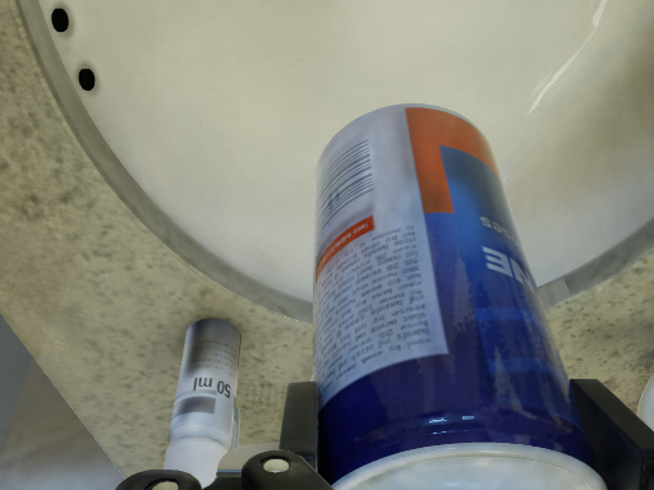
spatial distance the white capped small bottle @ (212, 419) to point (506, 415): 267 mm
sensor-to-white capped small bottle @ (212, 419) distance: 366 mm
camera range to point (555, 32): 438 mm
